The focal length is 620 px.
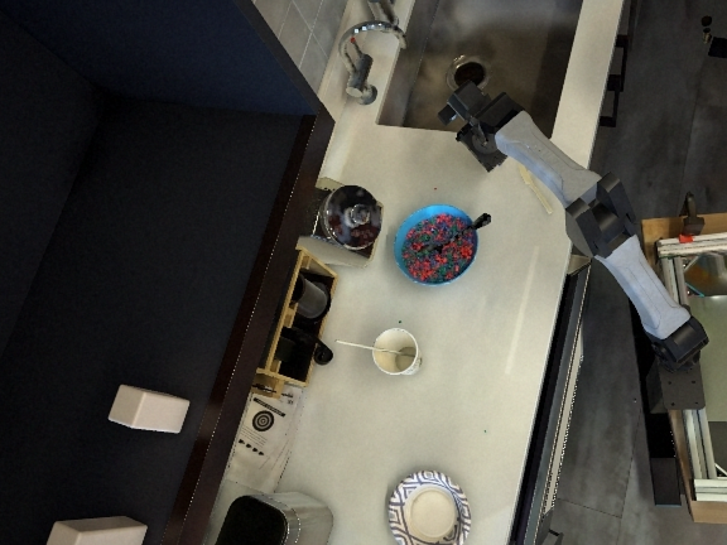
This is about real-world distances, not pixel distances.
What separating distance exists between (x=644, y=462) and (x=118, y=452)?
64.60 inches

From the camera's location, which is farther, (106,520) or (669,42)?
(669,42)

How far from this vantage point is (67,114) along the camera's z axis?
80.6cm

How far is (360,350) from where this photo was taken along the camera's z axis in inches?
51.42

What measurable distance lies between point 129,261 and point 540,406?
2.733 feet

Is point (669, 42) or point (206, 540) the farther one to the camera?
point (669, 42)

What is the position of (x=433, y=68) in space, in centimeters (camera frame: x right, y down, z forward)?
(18.7, -54.4, 164.6)

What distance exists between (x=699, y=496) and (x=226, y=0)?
1121 millimetres

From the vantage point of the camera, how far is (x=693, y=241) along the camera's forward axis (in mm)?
1250

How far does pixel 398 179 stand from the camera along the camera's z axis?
1.40 metres

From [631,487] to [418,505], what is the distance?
3.192ft

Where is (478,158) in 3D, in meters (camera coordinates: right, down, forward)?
(0.227, -0.225, 1.215)

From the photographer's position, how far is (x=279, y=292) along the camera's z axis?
722 mm

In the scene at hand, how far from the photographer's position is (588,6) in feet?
4.53

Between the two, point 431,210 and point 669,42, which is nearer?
point 431,210

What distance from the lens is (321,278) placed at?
4.507 ft

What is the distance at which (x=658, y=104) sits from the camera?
7.076 feet

